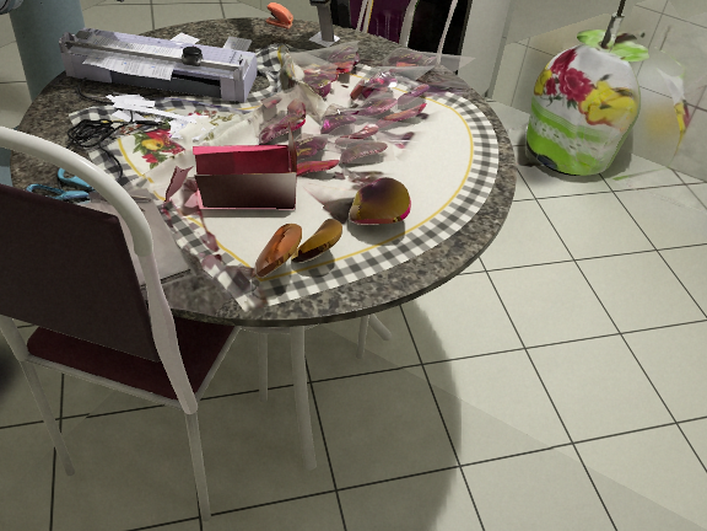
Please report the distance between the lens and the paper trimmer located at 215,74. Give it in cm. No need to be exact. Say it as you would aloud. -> one hundred forty-nine centimetres
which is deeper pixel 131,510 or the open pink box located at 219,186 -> pixel 131,510
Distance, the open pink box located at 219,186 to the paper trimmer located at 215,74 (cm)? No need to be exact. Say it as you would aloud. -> thirty-six centimetres
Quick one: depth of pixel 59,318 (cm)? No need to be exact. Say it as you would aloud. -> one hundred nineteen centimetres
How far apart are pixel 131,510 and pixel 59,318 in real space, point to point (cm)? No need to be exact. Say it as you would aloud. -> sixty-nine centimetres
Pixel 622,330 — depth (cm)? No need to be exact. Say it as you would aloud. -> two hundred twenty centimetres
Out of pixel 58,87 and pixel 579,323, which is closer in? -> pixel 58,87
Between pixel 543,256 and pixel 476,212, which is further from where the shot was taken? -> pixel 543,256
